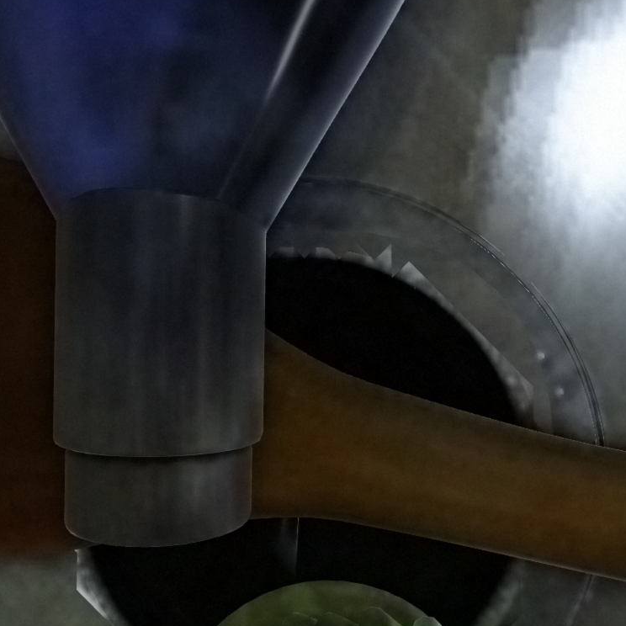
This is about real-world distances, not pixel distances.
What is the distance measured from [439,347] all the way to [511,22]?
0.064 meters

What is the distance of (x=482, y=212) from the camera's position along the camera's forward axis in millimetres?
113

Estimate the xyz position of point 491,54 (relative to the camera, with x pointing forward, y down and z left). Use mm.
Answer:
(115, -49, -34)

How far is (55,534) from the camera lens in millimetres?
96

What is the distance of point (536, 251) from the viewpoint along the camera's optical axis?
112 mm

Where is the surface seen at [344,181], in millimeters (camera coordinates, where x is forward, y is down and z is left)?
(112, -25, -6)

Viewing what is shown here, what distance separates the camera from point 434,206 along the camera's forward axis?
11.2 cm

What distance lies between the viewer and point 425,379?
0.407ft

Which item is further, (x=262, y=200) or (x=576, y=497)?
(x=576, y=497)

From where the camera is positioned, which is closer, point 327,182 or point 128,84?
point 128,84

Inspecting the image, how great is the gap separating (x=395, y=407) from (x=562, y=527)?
3.6 cm

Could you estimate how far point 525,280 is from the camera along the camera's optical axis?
11.2cm

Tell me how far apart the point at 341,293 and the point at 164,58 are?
66 mm

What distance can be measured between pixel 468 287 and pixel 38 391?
81 millimetres

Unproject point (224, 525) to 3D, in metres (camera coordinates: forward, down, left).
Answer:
(0.069, 0.027, 0.011)

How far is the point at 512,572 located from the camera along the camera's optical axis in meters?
0.109

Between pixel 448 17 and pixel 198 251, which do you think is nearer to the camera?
pixel 198 251

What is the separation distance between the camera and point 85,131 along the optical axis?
67mm

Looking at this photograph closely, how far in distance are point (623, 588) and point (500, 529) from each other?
0.032m

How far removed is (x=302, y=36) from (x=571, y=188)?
6.8cm

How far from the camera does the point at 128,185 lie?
0.066m
